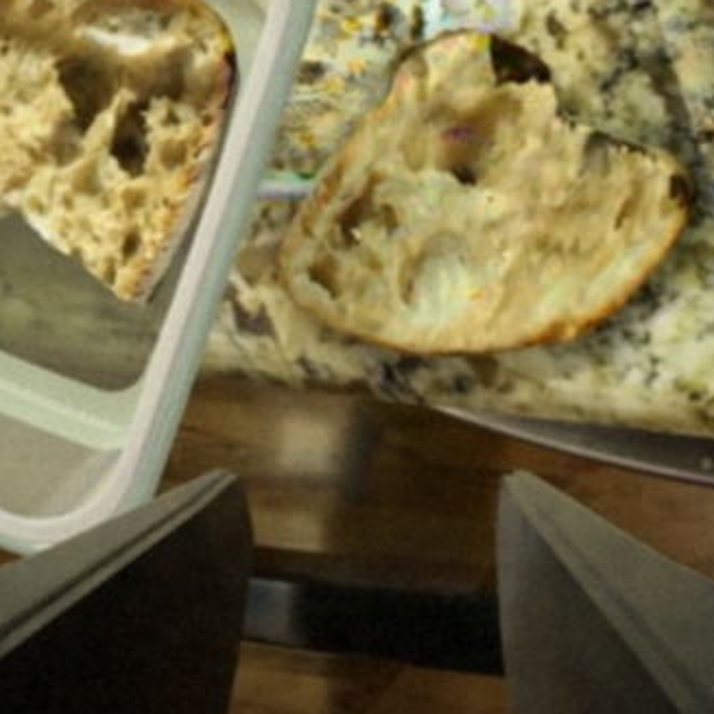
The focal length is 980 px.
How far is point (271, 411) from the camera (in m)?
1.22
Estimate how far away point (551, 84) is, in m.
0.26
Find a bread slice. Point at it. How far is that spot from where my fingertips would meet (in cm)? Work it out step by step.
Where the fingertips would meet: at (372, 503), depth ≈ 10.0 cm
Bread slice: at (488, 245), depth ≈ 26.3 cm
Forward = object depth - fingertip depth = 26.3 - 10.0 = 16.3 cm
Right of the fingertips ≈ 2.4 cm
Down from the fingertips ≈ -4.7 cm
Straight-line distance = sqrt(forward^2 + right^2 + down^2) = sqrt(16.3^2 + 2.4^2 + (-4.7)^2) = 17.1 cm
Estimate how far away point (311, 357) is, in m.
0.28
